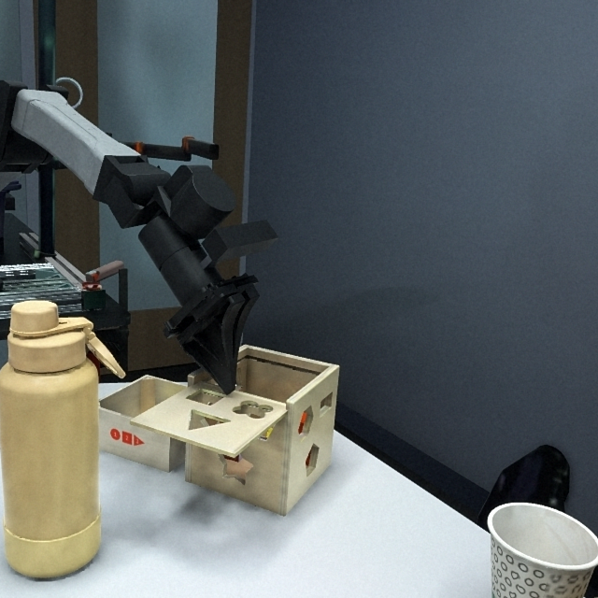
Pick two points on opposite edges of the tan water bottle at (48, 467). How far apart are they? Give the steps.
Physical span ≈ 8.7 cm
Edges: (1, 470), (99, 465)
Apparent span = √((99 − 1)² + (470 − 465)²) = 98 px
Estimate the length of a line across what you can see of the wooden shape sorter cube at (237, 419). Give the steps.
Physical span ≈ 19.4 cm
Edges: (213, 490), (263, 348)
Apparent span = √((263 − 213)² + (490 − 348)²) = 151 px
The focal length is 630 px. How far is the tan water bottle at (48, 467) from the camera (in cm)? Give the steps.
Depth = focal length × physical span ÷ apparent span = 630 × 8.7 ÷ 98 = 55.9 cm
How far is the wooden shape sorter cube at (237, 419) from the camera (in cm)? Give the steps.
Depth = focal length × physical span ÷ apparent span = 630 × 19.4 ÷ 151 = 80.9 cm
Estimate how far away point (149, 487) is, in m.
0.762
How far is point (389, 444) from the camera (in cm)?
239.2
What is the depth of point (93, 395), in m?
0.587
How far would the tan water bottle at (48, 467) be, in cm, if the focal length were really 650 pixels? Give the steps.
Depth = focal length × physical span ÷ apparent span = 650 × 8.7 ÷ 98 = 57.7 cm
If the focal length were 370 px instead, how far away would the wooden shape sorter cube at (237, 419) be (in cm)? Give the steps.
Depth = focal length × physical span ÷ apparent span = 370 × 19.4 ÷ 151 = 47.5 cm
